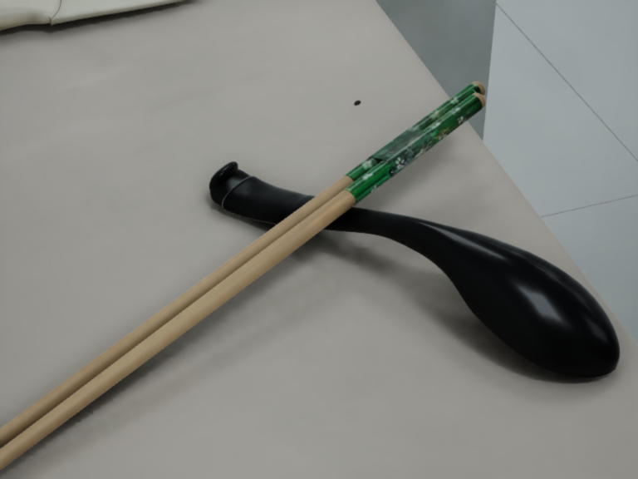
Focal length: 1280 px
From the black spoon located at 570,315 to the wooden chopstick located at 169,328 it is 0.130 meters.
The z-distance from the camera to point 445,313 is 0.446 meters.
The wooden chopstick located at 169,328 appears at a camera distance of 0.416 meters.
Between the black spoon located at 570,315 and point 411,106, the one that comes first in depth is the black spoon located at 570,315.
